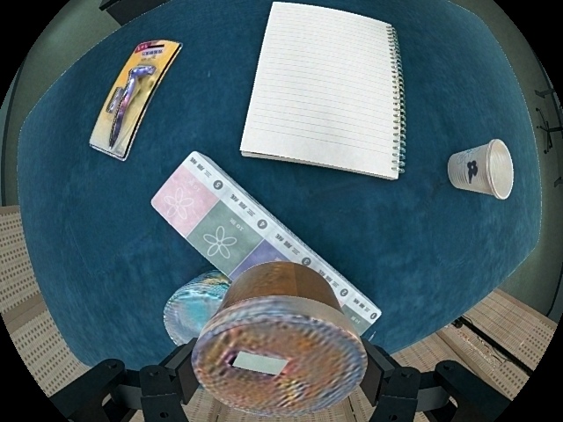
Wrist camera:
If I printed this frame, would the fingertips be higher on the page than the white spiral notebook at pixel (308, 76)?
No.
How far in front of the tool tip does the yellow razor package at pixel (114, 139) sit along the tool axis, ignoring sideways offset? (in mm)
The yellow razor package at pixel (114, 139) is 77 mm ahead.
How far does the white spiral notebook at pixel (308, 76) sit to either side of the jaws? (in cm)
3.2 cm right to line up with the white spiral notebook at pixel (308, 76).
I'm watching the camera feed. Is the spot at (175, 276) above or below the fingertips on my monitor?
In the photo, the spot at (175, 276) is above the fingertips.
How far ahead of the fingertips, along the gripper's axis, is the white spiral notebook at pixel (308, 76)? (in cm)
Something like 6.8 cm.
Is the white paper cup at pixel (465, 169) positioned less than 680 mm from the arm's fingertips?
yes
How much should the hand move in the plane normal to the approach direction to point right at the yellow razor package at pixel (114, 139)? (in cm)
The in-plane displacement from the gripper axis to the yellow razor package at pixel (114, 139) amounts to 22.4 cm left and 19.2 cm up.
